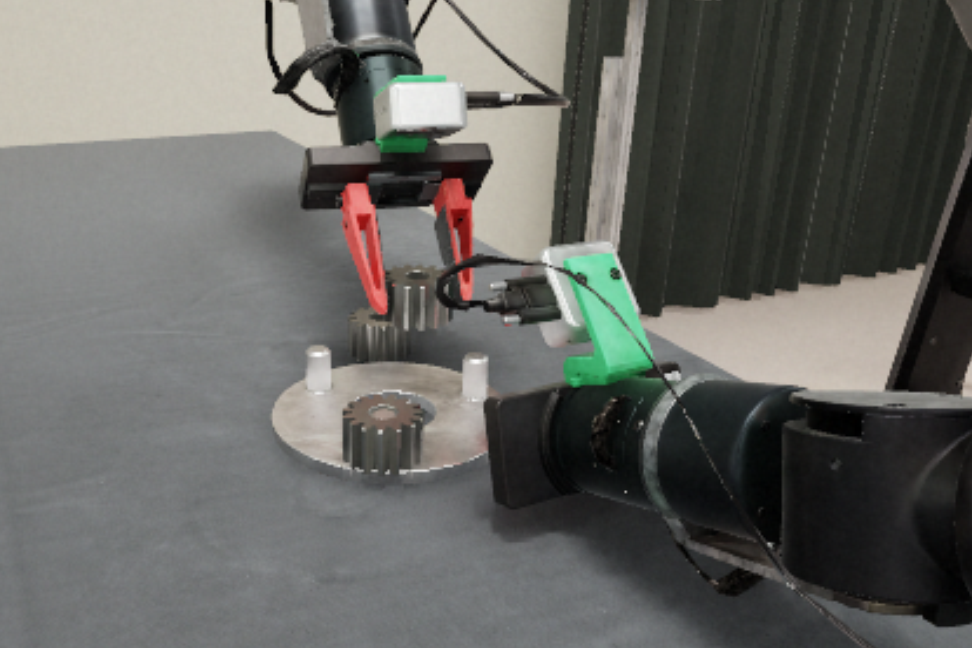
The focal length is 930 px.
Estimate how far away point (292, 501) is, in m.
0.462
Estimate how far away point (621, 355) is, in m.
0.412
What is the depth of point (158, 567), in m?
0.411
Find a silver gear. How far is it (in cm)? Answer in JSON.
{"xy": [400, 433], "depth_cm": 46.1}
